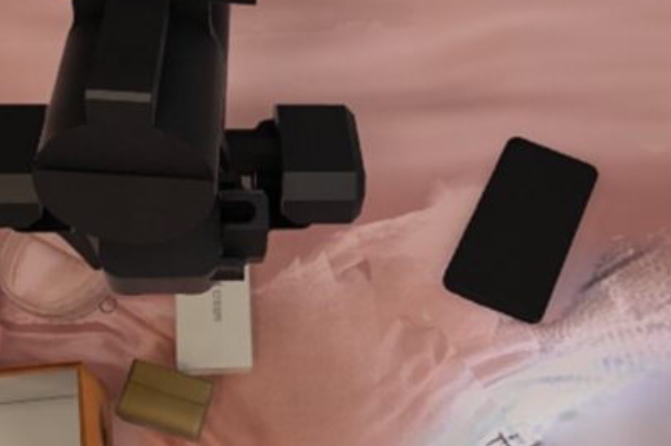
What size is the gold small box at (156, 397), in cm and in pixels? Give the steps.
Real size ≈ 6.0 cm
Edge pixels: (123, 388), (207, 413)
Apparent size = √((207 - 123)² + (413 - 388)²) = 88 px
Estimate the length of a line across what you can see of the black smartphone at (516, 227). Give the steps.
Real size ≈ 7.2 cm
Edge pixels: (473, 210), (570, 248)
Apparent size = √((570 - 473)² + (248 - 210)²) = 104 px
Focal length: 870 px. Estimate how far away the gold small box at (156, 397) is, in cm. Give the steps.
Depth = focal length · real size / apparent size = 870 · 6.0 / 88 = 59.3 cm
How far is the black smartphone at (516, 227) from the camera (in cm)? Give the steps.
Depth = focal length · real size / apparent size = 870 · 7.2 / 104 = 60.2 cm
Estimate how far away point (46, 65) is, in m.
0.732
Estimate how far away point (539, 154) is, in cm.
66.5
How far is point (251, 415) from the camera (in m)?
0.645
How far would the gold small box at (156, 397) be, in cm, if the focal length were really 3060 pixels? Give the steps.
Depth = focal length · real size / apparent size = 3060 · 6.0 / 88 = 208.6 cm
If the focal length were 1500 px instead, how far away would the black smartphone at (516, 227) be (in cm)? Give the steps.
Depth = focal length · real size / apparent size = 1500 · 7.2 / 104 = 103.8 cm
